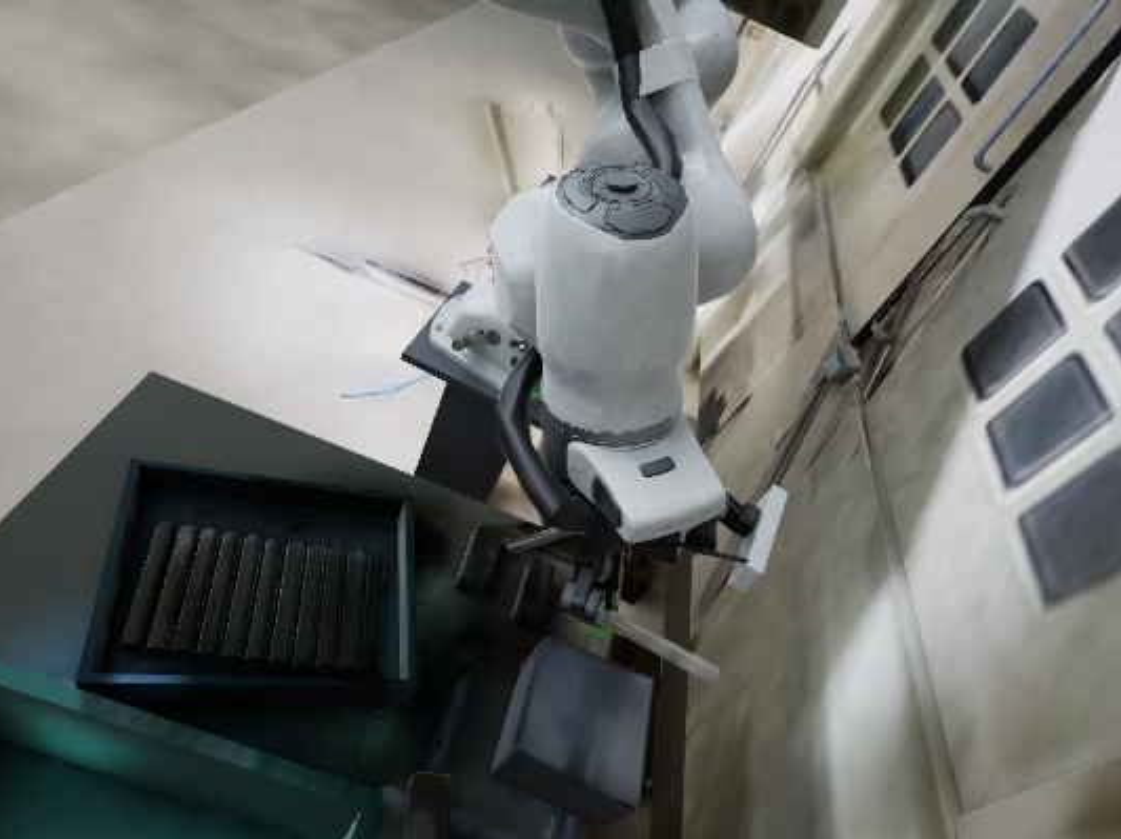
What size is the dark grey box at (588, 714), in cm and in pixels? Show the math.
Real span ≈ 13.4 cm
Edge pixels: (553, 804), (610, 660)
Apparent span = √((610 − 553)² + (804 − 660)²) = 155 px
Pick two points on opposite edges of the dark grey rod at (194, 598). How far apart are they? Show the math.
Real span ≈ 12.3 cm
Edge pixels: (180, 657), (212, 530)
Apparent span = √((212 − 180)² + (657 − 530)²) = 131 px
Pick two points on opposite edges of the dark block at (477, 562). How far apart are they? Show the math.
Real span ≈ 7.6 cm
Edge pixels: (466, 595), (490, 530)
Apparent span = √((490 − 466)² + (595 − 530)²) = 69 px
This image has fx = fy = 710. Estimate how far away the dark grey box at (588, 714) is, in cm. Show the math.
Depth = focal length × real span / apparent span = 710 × 13.4 / 155 = 61.4 cm
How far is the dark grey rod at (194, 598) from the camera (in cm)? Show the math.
Depth = focal length × real span / apparent span = 710 × 12.3 / 131 = 66.7 cm
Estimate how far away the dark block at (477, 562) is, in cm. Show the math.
Depth = focal length × real span / apparent span = 710 × 7.6 / 69 = 78.2 cm
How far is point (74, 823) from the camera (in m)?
0.514
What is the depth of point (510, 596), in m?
0.767
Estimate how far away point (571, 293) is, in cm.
36.4
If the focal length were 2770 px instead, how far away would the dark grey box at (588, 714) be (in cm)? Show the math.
Depth = focal length × real span / apparent span = 2770 × 13.4 / 155 = 239.5 cm
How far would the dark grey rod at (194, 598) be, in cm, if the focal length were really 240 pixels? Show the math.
Depth = focal length × real span / apparent span = 240 × 12.3 / 131 = 22.5 cm
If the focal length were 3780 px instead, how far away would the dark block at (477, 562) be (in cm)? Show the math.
Depth = focal length × real span / apparent span = 3780 × 7.6 / 69 = 416.3 cm
